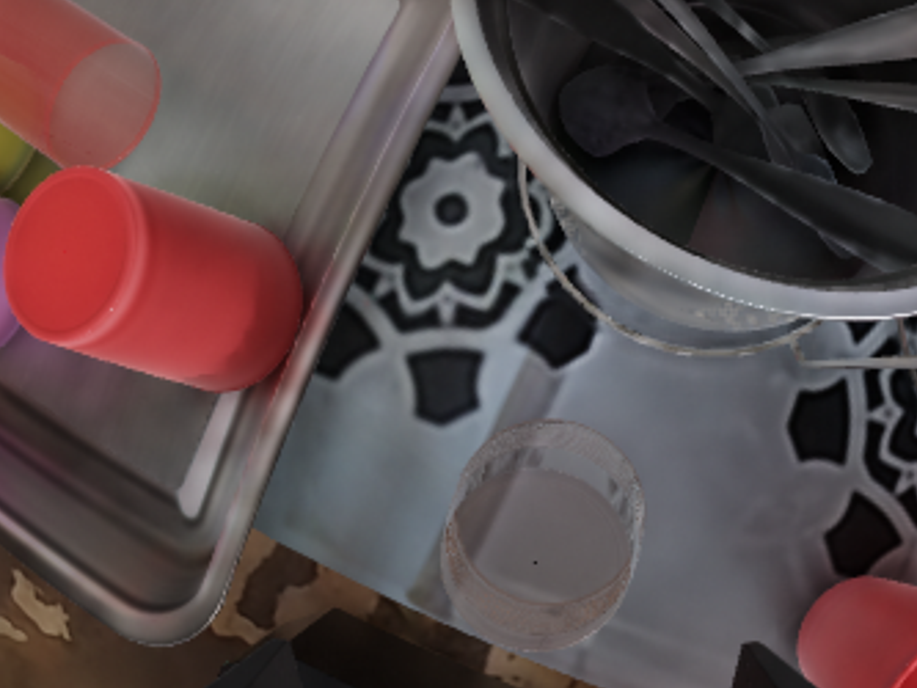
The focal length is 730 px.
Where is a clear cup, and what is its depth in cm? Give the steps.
Location: (527, 540)
Edges: (449, 504), (635, 566)
Apparent span = √((635 − 449)² + (566 − 504)²) = 196 px
Real span ≈ 5.3 cm
Depth = focal length × real span / apparent span = 730 × 5.3 / 196 = 19.7 cm
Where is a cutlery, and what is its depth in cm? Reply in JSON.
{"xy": [915, 28], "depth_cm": 18.6}
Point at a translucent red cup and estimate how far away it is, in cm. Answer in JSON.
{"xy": [28, 83], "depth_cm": 22.9}
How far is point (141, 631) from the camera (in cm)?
22.9
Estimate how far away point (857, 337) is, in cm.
27.2
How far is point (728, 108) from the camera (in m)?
0.235
